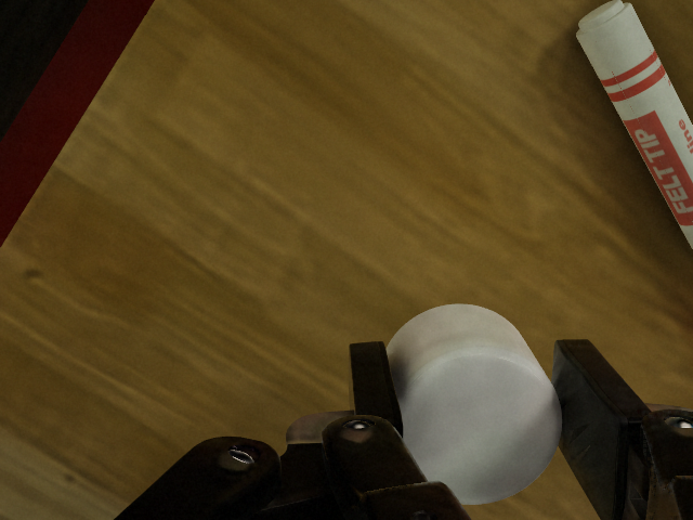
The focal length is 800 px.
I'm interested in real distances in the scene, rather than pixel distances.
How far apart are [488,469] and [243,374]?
0.339ft

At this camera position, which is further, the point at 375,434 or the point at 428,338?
the point at 428,338

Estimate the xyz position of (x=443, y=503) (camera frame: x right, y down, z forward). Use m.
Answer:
(0.012, 0.029, 0.096)

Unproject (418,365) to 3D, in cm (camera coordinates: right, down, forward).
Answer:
(1.4, 2.0, 15.2)

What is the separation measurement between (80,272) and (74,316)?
0.014 meters

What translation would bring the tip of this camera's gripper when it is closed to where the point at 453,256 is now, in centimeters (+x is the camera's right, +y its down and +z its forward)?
(0.6, -2.7, 6.0)

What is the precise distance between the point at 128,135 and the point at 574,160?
0.404 feet

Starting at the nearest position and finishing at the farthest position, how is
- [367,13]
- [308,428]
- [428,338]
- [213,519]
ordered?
1. [213,519]
2. [308,428]
3. [428,338]
4. [367,13]

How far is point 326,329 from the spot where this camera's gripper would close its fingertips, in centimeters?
7.3

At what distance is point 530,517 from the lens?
0.834 feet

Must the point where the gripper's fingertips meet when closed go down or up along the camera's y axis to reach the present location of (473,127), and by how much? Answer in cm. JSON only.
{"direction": "up", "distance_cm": 6.2}

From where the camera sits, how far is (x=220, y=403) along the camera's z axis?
0.242 metres

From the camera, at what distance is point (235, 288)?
231 mm

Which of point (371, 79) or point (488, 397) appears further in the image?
point (371, 79)

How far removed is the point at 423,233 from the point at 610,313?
2.39 inches

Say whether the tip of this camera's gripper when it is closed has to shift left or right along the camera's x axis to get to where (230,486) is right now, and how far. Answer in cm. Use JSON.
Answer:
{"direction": "left", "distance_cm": 4.0}

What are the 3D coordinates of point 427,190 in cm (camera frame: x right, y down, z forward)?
(2.3, -2.0, 22.3)

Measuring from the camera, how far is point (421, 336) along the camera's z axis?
0.162 meters

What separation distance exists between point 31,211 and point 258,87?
0.073 meters

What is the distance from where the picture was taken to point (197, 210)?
0.735 ft

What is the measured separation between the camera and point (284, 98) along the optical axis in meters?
0.215

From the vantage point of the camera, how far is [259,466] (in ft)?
0.372

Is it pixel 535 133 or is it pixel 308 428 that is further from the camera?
pixel 535 133

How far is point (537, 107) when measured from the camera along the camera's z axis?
0.711ft

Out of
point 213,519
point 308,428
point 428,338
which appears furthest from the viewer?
point 428,338

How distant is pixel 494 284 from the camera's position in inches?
9.10

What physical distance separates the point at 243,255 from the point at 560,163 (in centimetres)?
9.3
